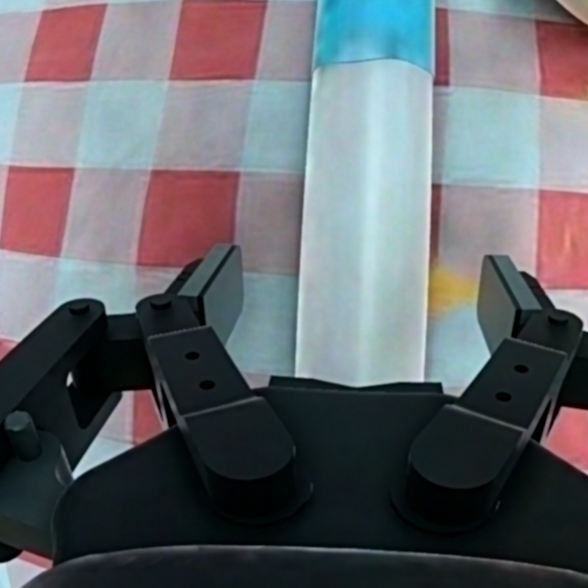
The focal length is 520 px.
Of the white blue roll near (362, 315) and the surface at (520, 15), the shallower in depth is the white blue roll near (362, 315).
In the real scene, the white blue roll near (362, 315) and the surface at (34, 110) are separated by 18.2 cm, point to point.
From where the picture was taken, the surface at (184, 279) is about 14.0 cm away.
From the lens, the surface at (21, 308) is about 21.8 cm away.
In camera coordinates, the surface at (136, 4) has a depth of 21.1 cm.
Along the camera's viewing axis, the surface at (34, 110) is 21.9 cm out.
The real-world distance between the surface at (136, 4) and the surface at (301, 70) is approximately 9.0 cm.
The range from the camera to the surface at (425, 372) is 19.5 cm.
